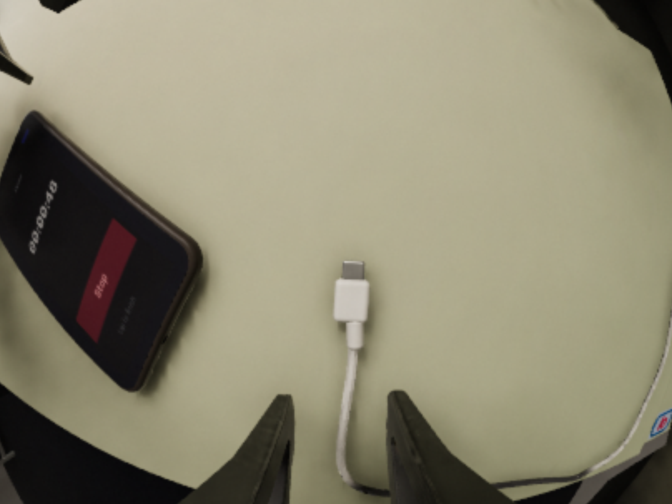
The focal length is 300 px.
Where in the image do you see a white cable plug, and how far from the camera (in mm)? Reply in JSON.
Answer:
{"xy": [353, 281], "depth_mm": 110}

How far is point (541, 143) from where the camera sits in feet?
0.378

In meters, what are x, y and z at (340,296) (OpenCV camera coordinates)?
(0.002, 0.016, 0.109)

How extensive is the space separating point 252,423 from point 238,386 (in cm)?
2.0

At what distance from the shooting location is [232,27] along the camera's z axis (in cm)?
11.3

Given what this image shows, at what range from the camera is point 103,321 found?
0.108 meters

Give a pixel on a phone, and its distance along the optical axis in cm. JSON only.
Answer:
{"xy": [60, 197], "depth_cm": 10.6}

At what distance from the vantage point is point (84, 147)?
0.115 metres

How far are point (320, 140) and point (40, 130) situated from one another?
16.5 cm

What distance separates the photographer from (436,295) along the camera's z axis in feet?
0.386

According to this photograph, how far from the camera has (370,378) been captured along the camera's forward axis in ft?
0.390

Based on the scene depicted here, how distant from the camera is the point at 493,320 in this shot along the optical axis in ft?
0.387

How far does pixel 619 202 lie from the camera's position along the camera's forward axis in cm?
11.6

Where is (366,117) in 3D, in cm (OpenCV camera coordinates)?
(1.3, -5.5, 11.5)

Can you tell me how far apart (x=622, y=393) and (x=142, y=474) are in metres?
1.574

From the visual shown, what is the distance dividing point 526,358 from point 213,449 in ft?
0.518
